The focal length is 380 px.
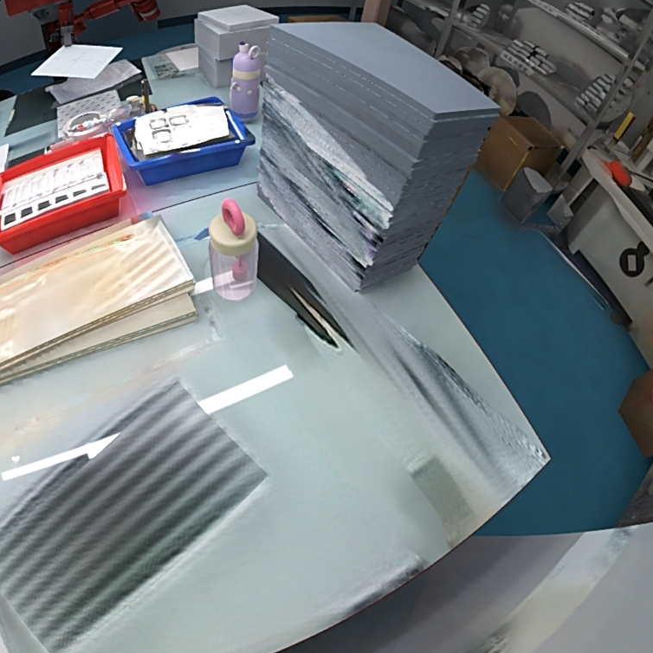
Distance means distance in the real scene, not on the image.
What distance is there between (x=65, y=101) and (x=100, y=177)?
1.644 ft

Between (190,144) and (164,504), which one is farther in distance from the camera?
(190,144)

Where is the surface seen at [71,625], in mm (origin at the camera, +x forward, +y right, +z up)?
(322, -329, -433)

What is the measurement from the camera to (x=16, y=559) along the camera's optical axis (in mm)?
340

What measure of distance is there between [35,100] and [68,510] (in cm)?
117.1

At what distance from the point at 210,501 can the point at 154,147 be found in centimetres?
63.9

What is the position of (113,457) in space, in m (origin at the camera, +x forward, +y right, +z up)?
(0.452, -0.293, -0.194)

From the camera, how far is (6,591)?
310 millimetres

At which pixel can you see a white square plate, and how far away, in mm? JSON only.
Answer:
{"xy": [86, 56], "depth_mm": 618}

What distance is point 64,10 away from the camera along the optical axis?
57.2 cm

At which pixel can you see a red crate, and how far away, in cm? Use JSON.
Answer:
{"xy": [40, 234], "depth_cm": 54.4}

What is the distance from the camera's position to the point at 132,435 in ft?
1.55

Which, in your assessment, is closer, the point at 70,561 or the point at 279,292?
the point at 70,561

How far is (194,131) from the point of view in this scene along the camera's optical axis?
2.167 ft

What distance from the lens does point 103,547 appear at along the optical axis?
39.2cm

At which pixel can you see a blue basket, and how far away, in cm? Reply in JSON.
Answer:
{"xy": [158, 168], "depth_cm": 64.7}

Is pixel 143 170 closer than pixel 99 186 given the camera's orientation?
No

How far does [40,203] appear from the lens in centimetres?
53.6

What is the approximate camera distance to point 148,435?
0.48 meters

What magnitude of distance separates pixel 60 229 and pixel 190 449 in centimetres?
47.4
